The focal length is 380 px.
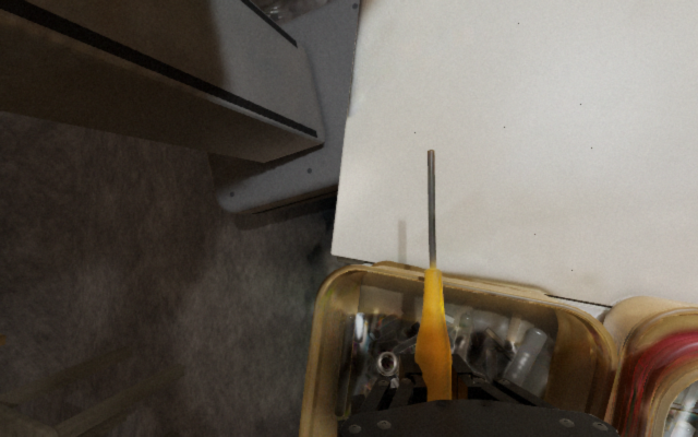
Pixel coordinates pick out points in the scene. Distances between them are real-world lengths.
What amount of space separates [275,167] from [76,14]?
55.7 centimetres

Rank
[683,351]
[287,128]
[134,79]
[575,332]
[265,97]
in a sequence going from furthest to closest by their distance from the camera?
[287,128] → [265,97] → [134,79] → [575,332] → [683,351]

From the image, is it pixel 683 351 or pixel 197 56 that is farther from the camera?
pixel 197 56

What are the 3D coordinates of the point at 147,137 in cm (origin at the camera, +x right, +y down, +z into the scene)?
(-29.2, -11.8, 54.7)

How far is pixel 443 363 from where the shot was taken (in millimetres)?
171

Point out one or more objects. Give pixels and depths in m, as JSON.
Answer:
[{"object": "orange screwdriver", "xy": [432, 346], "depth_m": 0.171}]

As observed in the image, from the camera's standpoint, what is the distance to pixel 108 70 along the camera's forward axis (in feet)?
1.183

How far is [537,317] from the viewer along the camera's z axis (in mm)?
237

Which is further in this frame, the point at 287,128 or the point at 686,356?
the point at 287,128

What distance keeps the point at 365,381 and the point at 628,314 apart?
6.83 inches

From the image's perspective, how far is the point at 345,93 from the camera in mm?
811

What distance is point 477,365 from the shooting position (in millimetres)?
246

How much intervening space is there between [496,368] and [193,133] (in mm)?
521

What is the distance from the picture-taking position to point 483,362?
0.247 metres

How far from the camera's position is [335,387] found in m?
0.268

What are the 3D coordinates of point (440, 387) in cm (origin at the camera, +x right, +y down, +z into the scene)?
(4.1, 7.6, 17.1)

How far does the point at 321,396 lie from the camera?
0.249m

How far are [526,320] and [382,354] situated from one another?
95mm
